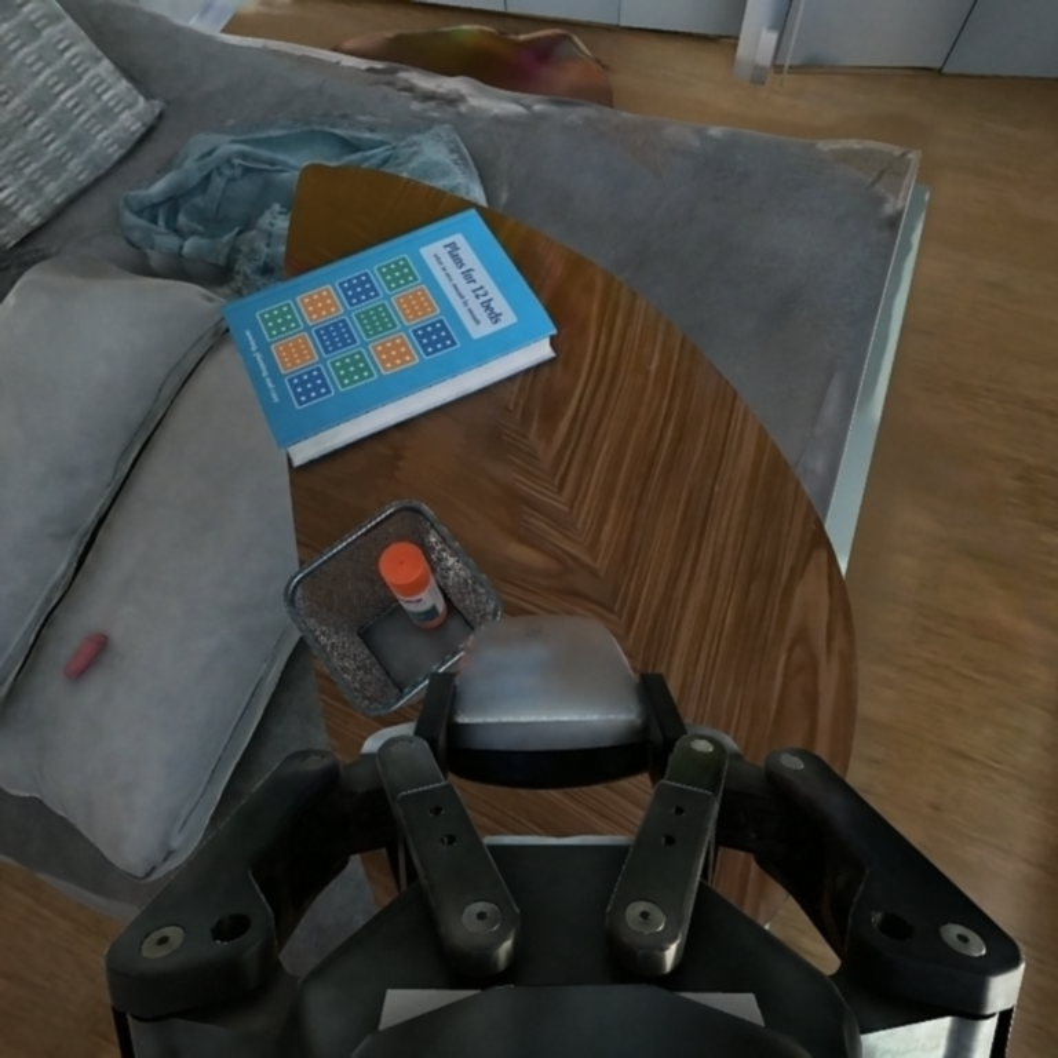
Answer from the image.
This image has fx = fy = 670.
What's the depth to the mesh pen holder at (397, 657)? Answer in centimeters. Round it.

~47 centimeters

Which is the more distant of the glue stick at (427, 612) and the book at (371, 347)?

the book

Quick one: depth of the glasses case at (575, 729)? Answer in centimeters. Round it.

~17 centimeters

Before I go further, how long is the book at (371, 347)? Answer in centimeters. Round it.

~23 centimeters

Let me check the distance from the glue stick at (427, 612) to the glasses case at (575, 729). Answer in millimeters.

~285 millimeters

